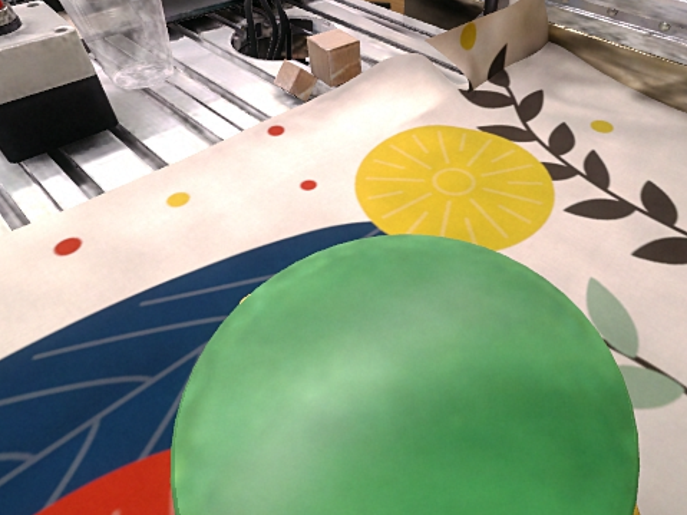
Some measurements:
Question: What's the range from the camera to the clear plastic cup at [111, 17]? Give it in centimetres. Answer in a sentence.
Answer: Relative to the camera, the clear plastic cup at [111, 17] sits at a depth of 34.3 cm.

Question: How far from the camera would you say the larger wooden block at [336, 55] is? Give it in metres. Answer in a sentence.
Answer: The distance between the lens and the larger wooden block at [336, 55] is 0.359 m.

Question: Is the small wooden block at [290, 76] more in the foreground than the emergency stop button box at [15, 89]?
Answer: no

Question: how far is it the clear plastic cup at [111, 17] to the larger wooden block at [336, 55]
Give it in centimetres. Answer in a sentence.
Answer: The segment joining the clear plastic cup at [111, 17] and the larger wooden block at [336, 55] has a length of 15.7 cm.

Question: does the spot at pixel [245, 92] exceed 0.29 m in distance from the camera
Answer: yes

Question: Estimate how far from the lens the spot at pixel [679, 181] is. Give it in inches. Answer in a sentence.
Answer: The distance between the lens and the spot at pixel [679, 181] is 10.6 in.

